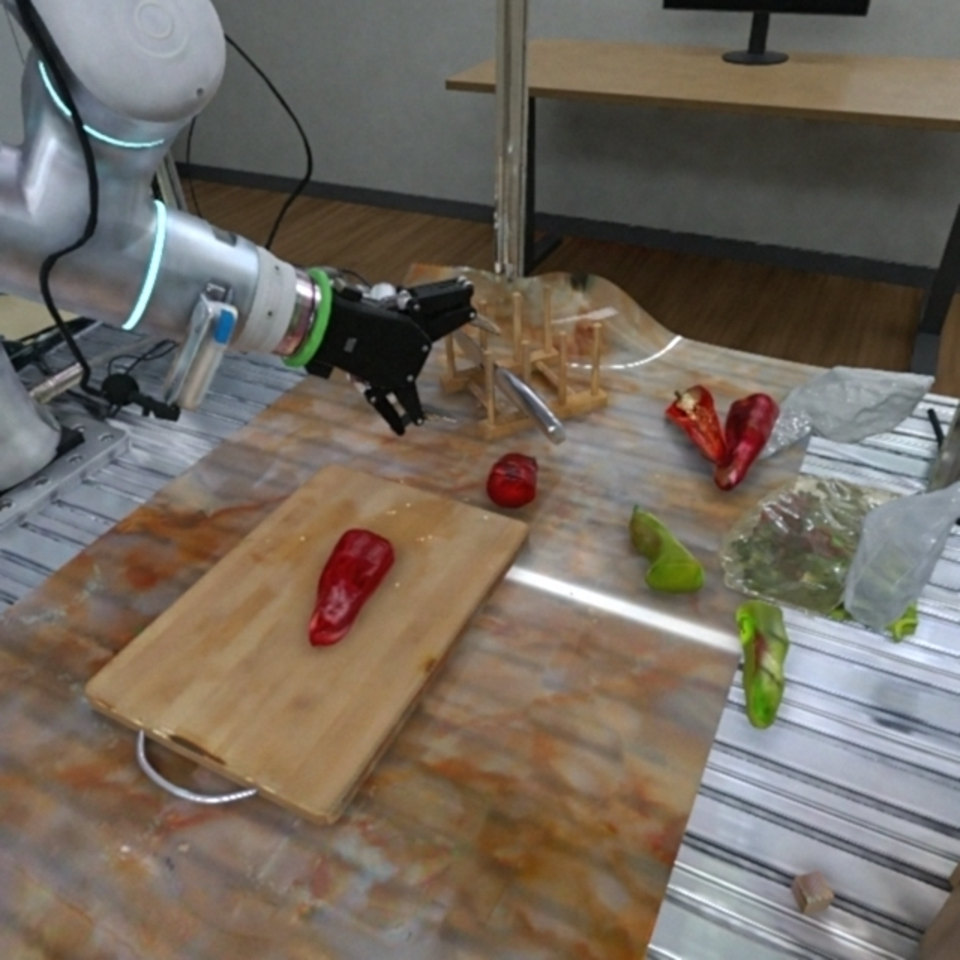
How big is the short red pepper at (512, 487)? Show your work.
Real size ≈ 5.9 cm
Edge pixels: (512, 451), (512, 508)
Size in pixels = 508 − 451 = 57 px
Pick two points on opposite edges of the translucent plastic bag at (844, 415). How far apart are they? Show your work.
Real size ≈ 8.5 cm
Edge pixels: (836, 367), (850, 443)
Size in pixels = √((850 − 836)² + (443 − 367)²) = 77 px
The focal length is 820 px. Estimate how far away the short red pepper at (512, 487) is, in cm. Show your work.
Distance = focal length × real size ÷ size in pixels = 820 × 5.9 ÷ 57 = 84.9 cm
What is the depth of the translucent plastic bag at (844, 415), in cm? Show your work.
Distance = focal length × real size ÷ size in pixels = 820 × 8.5 ÷ 77 = 90.5 cm
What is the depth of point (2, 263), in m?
0.552
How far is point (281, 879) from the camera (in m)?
0.532
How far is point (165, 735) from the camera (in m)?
0.604
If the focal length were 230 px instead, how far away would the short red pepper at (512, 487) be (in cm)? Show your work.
Distance = focal length × real size ÷ size in pixels = 230 × 5.9 ÷ 57 = 23.8 cm
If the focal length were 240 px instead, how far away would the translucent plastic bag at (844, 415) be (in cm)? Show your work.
Distance = focal length × real size ÷ size in pixels = 240 × 8.5 ÷ 77 = 26.5 cm
